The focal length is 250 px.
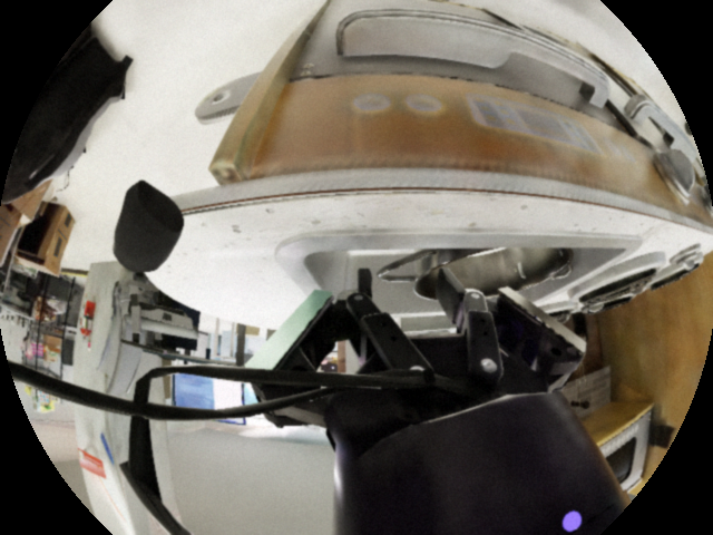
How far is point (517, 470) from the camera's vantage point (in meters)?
0.024

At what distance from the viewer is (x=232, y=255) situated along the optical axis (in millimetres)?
117

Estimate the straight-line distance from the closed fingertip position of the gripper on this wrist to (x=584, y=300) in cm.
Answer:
21.5

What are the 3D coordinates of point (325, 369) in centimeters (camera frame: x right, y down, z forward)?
(-20.0, 66.7, 153.0)

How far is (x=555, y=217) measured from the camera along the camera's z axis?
0.082m

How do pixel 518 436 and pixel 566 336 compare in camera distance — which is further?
pixel 566 336

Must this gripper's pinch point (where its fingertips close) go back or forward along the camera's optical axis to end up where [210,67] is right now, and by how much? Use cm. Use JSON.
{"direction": "forward", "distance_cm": 23.1}

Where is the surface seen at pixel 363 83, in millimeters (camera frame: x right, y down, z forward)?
(4, -101, 110)

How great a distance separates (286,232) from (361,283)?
59mm

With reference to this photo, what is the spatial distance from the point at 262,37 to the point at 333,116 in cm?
55.8

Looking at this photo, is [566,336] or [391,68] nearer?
[566,336]

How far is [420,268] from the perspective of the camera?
0.541 feet

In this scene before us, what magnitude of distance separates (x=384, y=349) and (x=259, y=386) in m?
0.044

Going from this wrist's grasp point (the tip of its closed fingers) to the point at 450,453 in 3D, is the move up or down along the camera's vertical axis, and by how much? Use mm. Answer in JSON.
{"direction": "down", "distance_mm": 24}

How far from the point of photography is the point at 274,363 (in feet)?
0.244

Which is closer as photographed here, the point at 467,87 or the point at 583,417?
the point at 467,87

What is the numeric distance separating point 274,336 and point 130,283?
1.703 metres

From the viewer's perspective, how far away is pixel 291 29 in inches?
13.96

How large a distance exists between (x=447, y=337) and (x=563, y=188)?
0.264ft

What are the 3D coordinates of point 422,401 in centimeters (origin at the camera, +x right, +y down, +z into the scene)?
(2.0, 4.1, 6.7)

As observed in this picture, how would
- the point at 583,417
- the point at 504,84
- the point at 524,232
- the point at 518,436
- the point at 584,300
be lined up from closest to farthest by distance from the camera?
the point at 518,436, the point at 524,232, the point at 504,84, the point at 584,300, the point at 583,417

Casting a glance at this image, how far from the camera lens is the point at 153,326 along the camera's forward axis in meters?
1.019

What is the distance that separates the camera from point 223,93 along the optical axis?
0.523 feet

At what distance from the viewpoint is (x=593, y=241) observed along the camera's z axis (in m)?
0.093

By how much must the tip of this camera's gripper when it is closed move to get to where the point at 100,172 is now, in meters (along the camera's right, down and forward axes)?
(-1.135, -0.418, 0.435)

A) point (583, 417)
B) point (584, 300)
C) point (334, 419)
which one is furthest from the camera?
point (583, 417)
